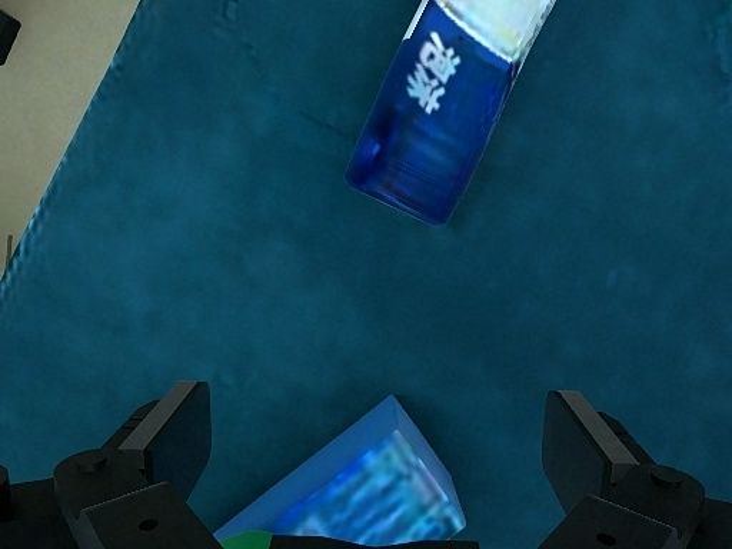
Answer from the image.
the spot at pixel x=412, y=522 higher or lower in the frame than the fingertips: lower
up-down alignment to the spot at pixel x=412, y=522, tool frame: down by 8.6 centimeters
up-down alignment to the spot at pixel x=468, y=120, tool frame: up by 7.9 centimeters
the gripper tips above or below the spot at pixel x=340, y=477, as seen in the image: above
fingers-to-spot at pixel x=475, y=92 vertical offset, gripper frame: up by 8.9 centimeters
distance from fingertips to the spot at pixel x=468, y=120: 12.5 centimeters
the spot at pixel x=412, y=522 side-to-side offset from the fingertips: right by 1.5 centimeters
